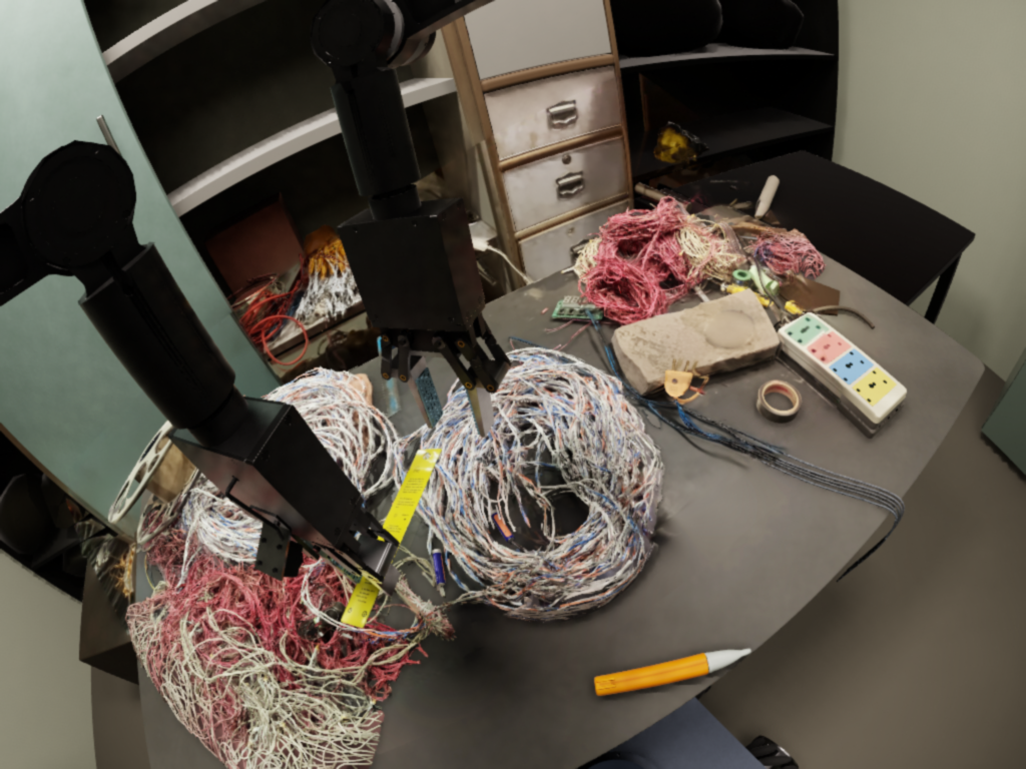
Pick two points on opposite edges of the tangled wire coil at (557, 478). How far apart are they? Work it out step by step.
Physical size ≈ 28.6 cm
Endpoints: (428, 527), (654, 443)
Apparent size = √((654 - 428)² + (527 - 443)²) = 241 px
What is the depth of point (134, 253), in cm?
14.8
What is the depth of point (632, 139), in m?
1.412
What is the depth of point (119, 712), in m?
0.930
